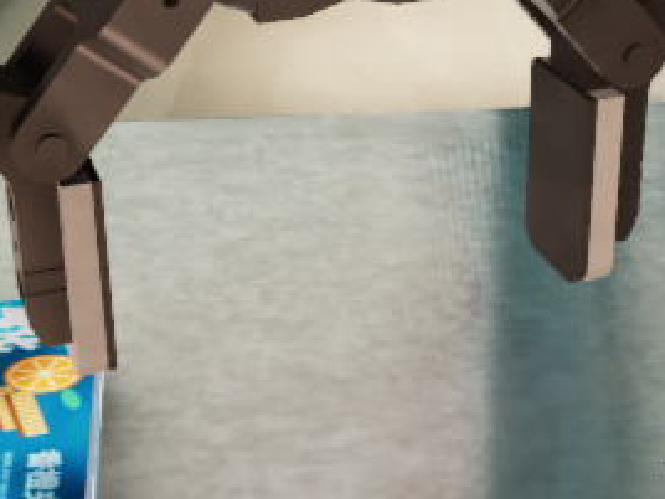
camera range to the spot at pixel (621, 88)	0.26 meters.
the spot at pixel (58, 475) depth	0.61 meters.
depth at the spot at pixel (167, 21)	0.22 meters.
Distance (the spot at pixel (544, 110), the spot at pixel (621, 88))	0.02 meters.
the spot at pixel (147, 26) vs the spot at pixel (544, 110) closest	The spot at pixel (147, 26).
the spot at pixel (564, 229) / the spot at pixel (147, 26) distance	0.10 meters.
